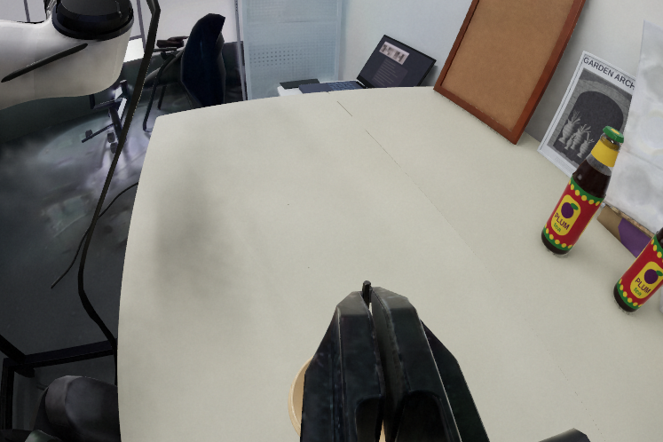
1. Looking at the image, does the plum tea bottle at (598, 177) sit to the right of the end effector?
yes
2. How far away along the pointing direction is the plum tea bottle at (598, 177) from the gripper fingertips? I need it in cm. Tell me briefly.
The axial distance from the jaws to the plum tea bottle at (598, 177) is 17.1 cm.
